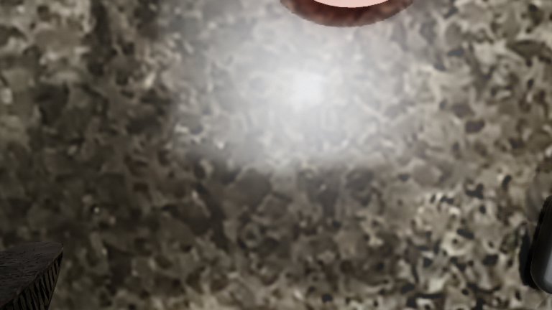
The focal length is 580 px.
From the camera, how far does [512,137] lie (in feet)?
0.887

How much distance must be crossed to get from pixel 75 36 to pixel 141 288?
0.411 ft

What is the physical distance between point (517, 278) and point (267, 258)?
11.7 centimetres

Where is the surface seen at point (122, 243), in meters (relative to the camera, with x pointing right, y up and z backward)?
(-0.074, -0.043, -0.281)

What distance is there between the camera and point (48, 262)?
165 mm

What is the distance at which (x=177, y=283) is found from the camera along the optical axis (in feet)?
0.920

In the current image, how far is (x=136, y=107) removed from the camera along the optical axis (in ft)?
0.917

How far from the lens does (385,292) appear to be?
27.5 cm

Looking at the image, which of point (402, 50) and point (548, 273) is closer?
point (548, 273)

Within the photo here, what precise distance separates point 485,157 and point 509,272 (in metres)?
0.055

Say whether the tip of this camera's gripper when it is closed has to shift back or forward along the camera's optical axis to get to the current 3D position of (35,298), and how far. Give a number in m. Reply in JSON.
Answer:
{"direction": "back", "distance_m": 0.043}

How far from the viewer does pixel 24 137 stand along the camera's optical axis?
283mm

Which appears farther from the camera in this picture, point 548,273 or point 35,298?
point 548,273

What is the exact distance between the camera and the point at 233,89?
27.7cm

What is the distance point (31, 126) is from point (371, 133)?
0.163 metres

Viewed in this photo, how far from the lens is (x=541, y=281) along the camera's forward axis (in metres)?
0.252

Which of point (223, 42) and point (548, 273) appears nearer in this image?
point (548, 273)

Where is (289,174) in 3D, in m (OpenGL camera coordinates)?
(0.006, -0.009, -0.276)

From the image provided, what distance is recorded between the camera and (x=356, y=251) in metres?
0.275

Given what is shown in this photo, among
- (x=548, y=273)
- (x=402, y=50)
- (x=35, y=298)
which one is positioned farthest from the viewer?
(x=402, y=50)

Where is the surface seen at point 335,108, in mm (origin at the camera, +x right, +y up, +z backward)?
(28, 22, -274)

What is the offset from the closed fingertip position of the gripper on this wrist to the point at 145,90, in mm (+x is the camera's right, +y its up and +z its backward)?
(4, 10, -80)

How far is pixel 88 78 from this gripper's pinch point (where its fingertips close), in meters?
0.086

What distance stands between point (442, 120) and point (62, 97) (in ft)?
0.594

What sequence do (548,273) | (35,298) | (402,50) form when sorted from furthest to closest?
(402,50), (548,273), (35,298)

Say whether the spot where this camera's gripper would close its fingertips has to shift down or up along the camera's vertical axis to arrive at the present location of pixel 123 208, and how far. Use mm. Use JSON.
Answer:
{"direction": "down", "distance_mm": 47}

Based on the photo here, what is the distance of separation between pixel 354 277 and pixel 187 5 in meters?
0.151
